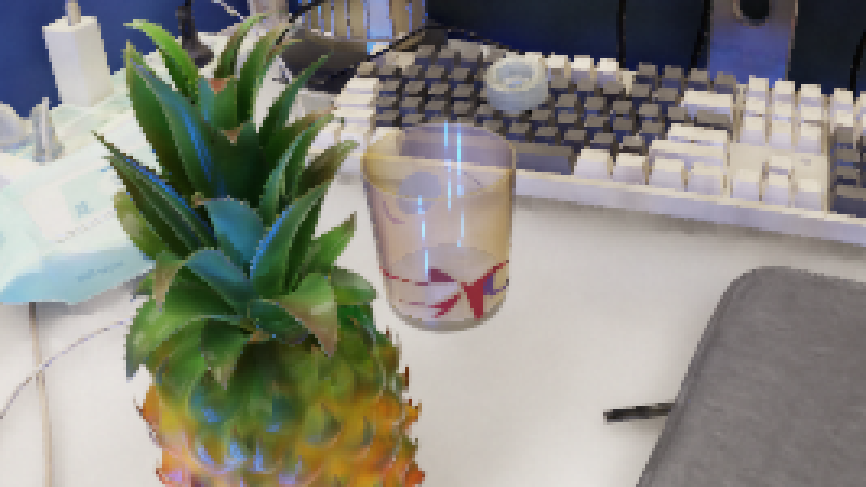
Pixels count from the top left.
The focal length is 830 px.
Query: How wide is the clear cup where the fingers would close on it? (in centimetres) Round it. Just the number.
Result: 7
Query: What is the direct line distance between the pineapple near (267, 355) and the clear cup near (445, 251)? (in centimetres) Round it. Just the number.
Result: 16
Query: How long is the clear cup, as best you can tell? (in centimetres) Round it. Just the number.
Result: 11
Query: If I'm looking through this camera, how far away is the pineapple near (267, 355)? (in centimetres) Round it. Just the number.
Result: 27
